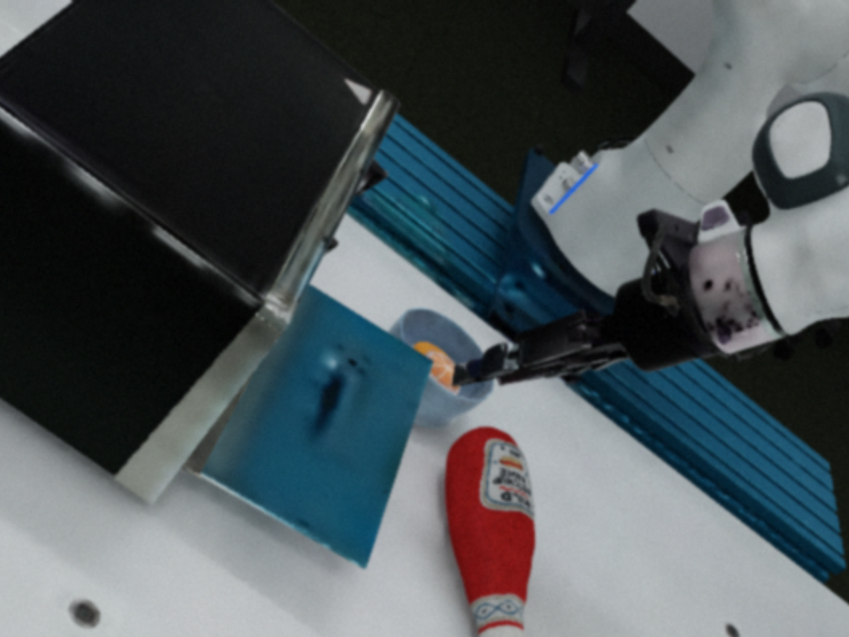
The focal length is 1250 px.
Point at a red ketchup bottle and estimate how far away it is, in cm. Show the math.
Location: (485, 463)
Opposite edges: (452, 552), (534, 541)
Size in pixels = sqrt((534 - 452)^2 + (552 - 541)^2) = 83 px
Real size ≈ 7.1 cm
Distance from the camera = focal length * real size / size in pixels = 1250 * 7.1 / 83 = 106.9 cm
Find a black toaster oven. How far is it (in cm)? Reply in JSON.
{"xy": [181, 286], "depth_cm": 78.0}
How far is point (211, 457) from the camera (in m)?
0.91
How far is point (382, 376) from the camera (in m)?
1.09
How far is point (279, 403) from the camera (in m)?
0.99
